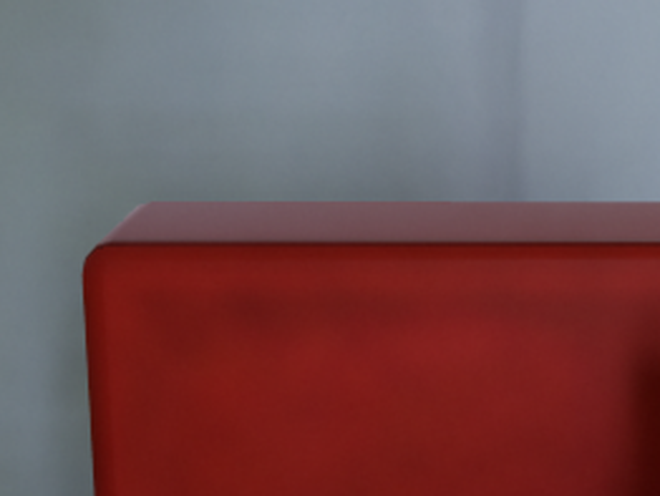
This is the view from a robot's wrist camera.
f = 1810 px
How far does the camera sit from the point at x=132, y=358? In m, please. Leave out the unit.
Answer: 0.085
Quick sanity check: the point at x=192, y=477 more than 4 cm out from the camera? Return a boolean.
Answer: true
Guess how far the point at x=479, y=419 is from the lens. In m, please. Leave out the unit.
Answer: 0.084
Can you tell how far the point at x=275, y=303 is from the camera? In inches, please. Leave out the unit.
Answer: 3.3
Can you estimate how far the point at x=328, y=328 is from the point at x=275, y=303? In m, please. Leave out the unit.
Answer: 0.003
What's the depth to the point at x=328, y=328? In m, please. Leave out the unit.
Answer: 0.084
